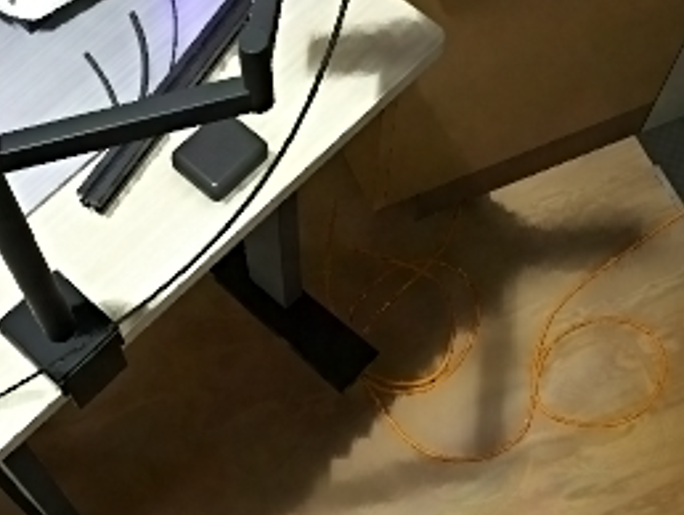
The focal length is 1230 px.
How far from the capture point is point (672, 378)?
1.884 meters

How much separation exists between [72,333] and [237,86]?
12.75 inches

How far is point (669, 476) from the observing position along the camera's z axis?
1817mm

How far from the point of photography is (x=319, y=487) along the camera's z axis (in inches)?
71.26

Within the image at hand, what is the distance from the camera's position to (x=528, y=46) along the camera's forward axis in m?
1.632

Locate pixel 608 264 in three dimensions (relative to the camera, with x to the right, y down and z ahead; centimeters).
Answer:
(41.1, 1.2, 196.0)

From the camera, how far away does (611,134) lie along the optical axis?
2.026m

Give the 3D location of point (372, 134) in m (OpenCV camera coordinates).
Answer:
(0.040, -0.169, 1.717)

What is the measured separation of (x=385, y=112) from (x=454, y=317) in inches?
16.62

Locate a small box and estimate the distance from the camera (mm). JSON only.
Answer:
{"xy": [205, 149], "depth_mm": 1097}

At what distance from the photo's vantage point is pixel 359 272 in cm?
196.7

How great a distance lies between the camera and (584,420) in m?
1.855

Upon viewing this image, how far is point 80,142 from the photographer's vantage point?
2.549 feet
